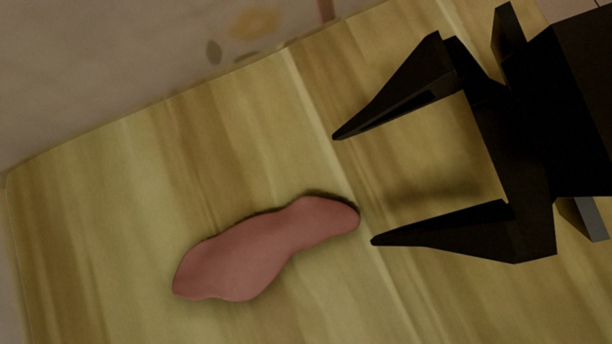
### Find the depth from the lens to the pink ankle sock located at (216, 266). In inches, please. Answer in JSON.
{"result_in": 10.6}

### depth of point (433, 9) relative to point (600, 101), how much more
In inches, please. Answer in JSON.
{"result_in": 9.2}

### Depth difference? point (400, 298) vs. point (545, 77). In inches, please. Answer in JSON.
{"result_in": 7.1}

